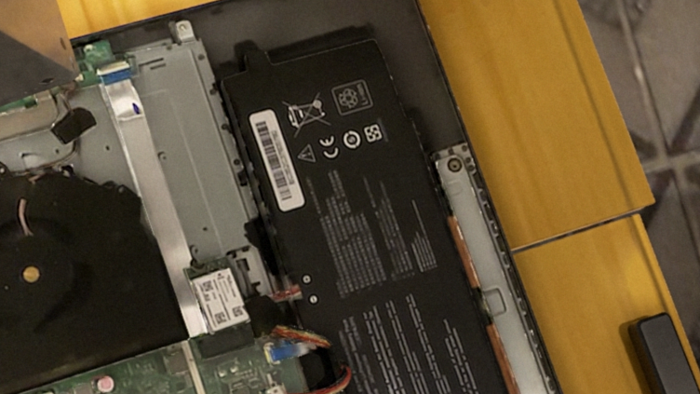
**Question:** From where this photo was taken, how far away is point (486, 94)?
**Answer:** ~64.4 centimetres

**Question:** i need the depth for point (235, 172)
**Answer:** ~60.1 centimetres

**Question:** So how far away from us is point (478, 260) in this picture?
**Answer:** ~61.3 centimetres

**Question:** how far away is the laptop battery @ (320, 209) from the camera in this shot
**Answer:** ~59.7 centimetres

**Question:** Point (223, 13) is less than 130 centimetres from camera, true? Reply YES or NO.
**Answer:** YES

